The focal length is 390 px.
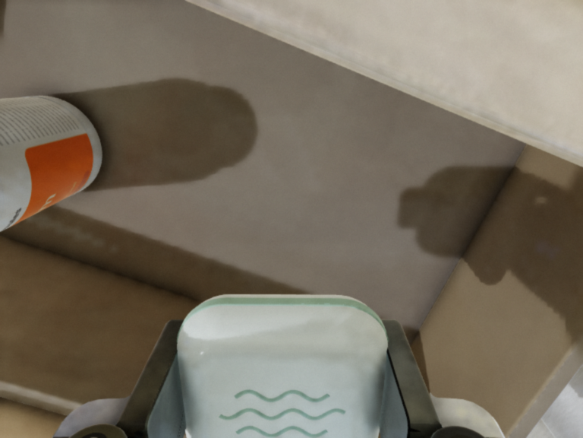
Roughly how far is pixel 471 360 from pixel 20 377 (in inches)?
7.47

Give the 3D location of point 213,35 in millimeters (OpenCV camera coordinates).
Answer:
(-37, -86, 184)

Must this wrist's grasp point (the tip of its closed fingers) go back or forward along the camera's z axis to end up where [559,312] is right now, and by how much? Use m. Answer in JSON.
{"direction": "forward", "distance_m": 0.030}

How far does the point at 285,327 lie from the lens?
9.0cm

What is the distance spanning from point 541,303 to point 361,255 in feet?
0.294

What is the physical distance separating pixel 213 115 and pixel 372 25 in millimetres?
153

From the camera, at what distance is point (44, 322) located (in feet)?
0.573

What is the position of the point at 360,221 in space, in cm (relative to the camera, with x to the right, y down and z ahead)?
(3.8, 0.1, 21.5)

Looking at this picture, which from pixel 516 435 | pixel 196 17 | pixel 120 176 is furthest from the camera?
pixel 120 176

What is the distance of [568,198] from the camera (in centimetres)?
16.1

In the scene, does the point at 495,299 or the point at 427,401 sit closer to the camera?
the point at 427,401

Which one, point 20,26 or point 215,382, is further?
point 20,26

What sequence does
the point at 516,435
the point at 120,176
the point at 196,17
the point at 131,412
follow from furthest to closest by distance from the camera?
the point at 120,176 → the point at 196,17 → the point at 516,435 → the point at 131,412

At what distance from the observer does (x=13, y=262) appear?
0.203 m

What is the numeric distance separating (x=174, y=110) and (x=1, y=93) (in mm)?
85

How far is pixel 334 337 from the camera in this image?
0.293ft

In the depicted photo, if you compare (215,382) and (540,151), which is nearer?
(215,382)

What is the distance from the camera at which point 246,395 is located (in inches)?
3.63

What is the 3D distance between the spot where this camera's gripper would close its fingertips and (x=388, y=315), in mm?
133

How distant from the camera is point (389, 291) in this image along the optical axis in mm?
229

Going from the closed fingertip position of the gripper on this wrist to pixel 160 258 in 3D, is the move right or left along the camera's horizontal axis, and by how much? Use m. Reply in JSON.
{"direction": "left", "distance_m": 0.072}

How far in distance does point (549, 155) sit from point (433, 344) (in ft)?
0.371

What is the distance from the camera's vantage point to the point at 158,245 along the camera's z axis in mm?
220

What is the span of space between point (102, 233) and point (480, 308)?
0.665ft

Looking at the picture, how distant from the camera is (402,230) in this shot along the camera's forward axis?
21.6 cm

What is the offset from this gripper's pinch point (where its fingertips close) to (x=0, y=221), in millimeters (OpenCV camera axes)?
(-99, -36, 19)

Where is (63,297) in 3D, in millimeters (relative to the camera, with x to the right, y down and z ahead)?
(-113, 39, 193)
